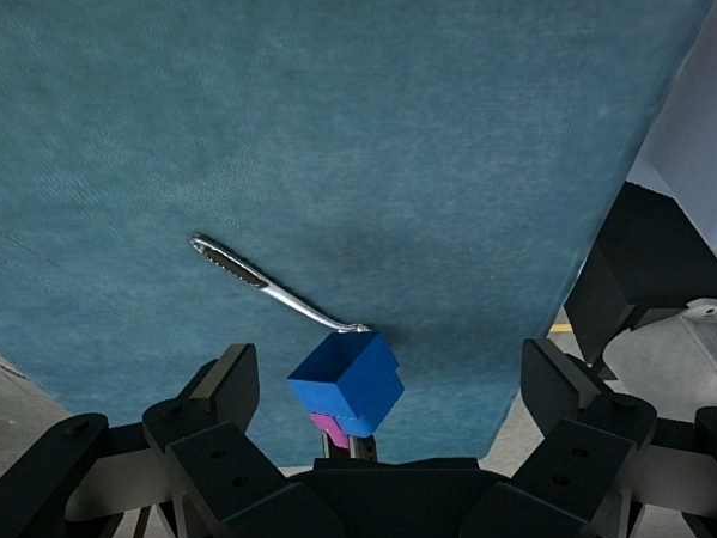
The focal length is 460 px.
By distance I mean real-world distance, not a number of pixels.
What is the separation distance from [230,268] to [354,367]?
0.185 m

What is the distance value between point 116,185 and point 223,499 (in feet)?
1.278

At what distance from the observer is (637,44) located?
12.16 inches

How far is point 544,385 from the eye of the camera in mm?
127

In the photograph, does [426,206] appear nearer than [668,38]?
No

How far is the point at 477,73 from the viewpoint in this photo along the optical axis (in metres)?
0.322

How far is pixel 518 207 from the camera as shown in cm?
41.7

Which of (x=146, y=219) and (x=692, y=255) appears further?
(x=692, y=255)

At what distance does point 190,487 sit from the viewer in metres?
0.075

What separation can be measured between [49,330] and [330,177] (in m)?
0.422

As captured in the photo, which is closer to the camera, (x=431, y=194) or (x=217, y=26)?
(x=217, y=26)

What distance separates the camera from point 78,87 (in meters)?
0.326

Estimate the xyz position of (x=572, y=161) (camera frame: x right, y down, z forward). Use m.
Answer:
(0.178, -0.089, 0.380)

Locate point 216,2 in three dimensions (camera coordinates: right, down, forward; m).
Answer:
(-0.089, -0.167, 0.286)

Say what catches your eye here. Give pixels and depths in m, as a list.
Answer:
- blue block (348, 371): 0.341 m
- silver ladle (214, 257): 0.447 m

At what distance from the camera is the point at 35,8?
0.287 m

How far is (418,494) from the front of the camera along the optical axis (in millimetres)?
77

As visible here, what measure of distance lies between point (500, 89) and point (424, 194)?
10.7 centimetres
